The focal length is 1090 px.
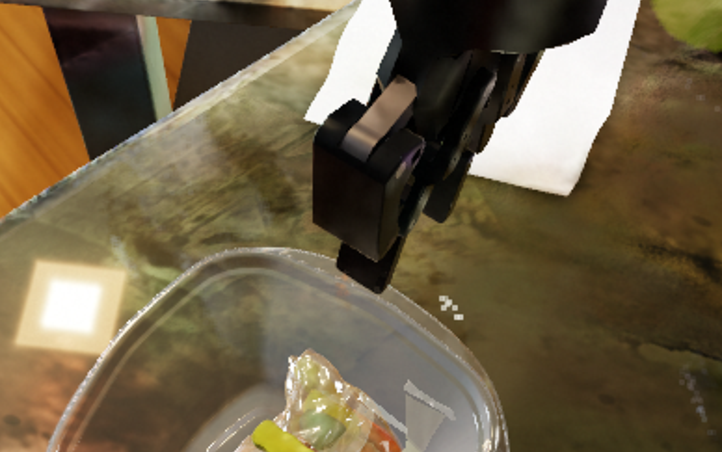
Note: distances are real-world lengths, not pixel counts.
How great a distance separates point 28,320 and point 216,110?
0.520 ft

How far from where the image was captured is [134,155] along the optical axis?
23.31 inches

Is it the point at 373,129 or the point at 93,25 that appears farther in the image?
the point at 93,25

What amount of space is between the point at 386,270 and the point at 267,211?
0.184m

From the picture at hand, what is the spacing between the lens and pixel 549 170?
1.945 feet

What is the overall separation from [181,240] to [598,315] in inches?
8.58

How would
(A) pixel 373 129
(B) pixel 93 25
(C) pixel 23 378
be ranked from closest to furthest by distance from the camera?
1. (A) pixel 373 129
2. (C) pixel 23 378
3. (B) pixel 93 25

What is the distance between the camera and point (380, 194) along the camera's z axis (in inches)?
12.83

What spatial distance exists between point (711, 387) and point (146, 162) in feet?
1.033

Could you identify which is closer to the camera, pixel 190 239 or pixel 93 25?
pixel 190 239

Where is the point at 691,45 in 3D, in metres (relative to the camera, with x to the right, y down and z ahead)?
(0.192, -0.105, 0.651)

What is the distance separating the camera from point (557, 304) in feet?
1.839

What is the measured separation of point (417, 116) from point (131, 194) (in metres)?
0.277

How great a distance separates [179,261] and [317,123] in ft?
0.372

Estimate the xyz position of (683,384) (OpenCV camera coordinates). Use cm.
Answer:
(15.9, 7.8, 54.2)

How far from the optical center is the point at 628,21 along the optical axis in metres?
0.656

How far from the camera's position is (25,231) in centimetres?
56.5

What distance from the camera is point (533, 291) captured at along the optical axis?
1.849 ft

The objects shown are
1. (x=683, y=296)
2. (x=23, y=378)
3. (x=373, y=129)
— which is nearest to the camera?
(x=373, y=129)

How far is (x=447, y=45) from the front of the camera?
32.2cm

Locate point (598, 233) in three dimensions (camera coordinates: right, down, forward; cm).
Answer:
(12.5, 0.4, 58.3)

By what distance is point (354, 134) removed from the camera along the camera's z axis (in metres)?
0.324
